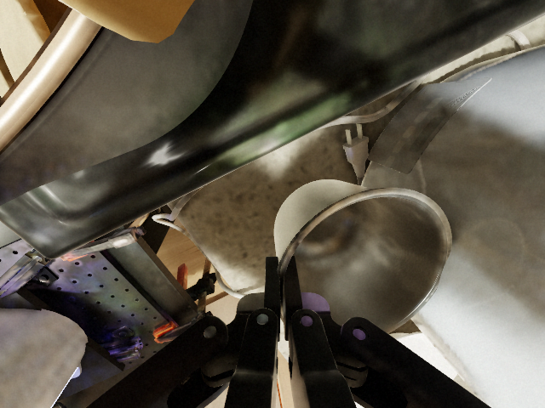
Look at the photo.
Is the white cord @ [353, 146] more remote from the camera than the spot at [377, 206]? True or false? true
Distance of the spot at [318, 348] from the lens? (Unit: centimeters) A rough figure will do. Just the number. 7
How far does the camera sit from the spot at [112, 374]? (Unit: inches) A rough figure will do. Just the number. 15
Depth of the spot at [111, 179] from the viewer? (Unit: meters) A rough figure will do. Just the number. 0.16
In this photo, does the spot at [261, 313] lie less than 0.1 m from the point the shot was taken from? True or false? true
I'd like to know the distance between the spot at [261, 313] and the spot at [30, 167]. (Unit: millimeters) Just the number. 78
